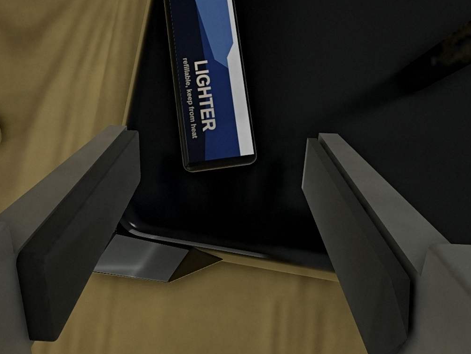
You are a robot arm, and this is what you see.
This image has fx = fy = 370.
| TCP lateral offset to the lighter | left by 0.3 centimeters |
| TCP lateral offset to the surface at (198, 208) | left by 0.7 centimeters |
| TCP lateral offset to the surface at (146, 275) | left by 2.5 centimeters |
| TCP lateral offset to the surface at (22, 56) | left by 8.0 centimeters |
